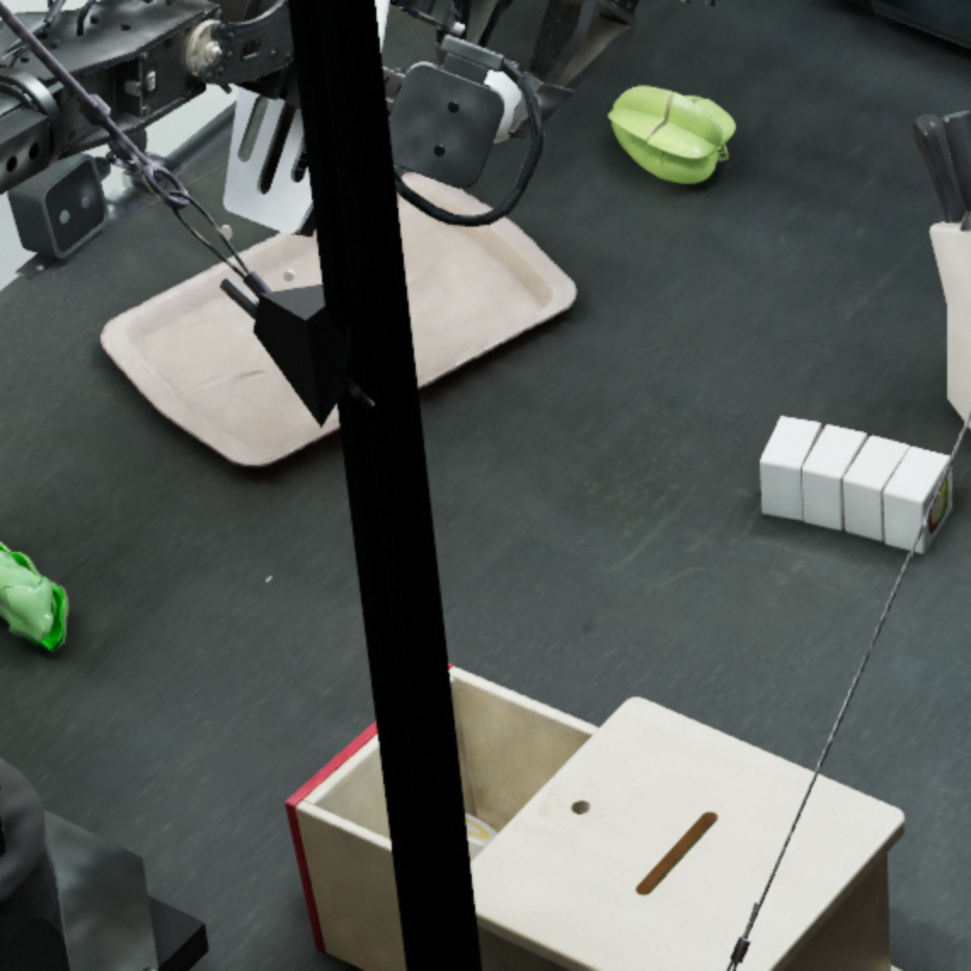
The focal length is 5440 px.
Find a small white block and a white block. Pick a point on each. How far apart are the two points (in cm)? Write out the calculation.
Small white block: pixel (781, 455), depth ≈ 270.0 cm
White block: pixel (881, 452), depth ≈ 269.9 cm
Gap in the image plane ≈ 5.0 cm
Depth gap = 270.0 − 269.9 = 0.1 cm
Straight-line distance = √(gap in the image plane² + depth gap²) = √(5.0² + 0.1²) = 5.0 cm
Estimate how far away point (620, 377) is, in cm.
281.0
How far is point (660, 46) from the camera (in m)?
3.029
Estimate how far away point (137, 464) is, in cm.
277.5
